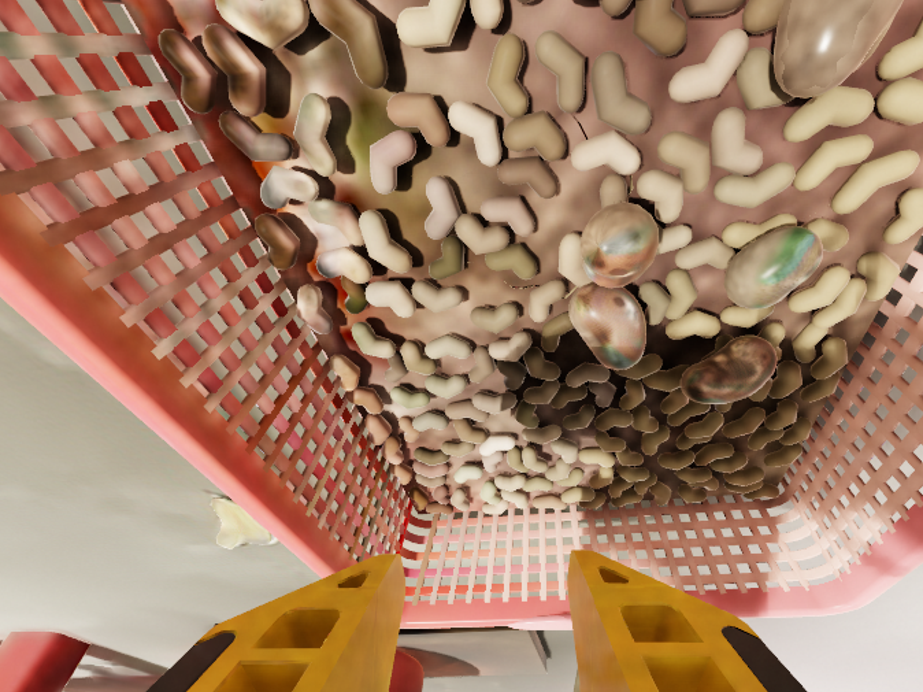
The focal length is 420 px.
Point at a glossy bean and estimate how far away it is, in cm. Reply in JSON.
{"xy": [603, 314], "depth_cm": 13.5}
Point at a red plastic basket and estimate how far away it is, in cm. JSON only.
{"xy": [118, 343], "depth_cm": 10.0}
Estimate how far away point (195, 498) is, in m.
0.29
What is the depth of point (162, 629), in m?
0.51
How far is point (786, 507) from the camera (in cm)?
29.0
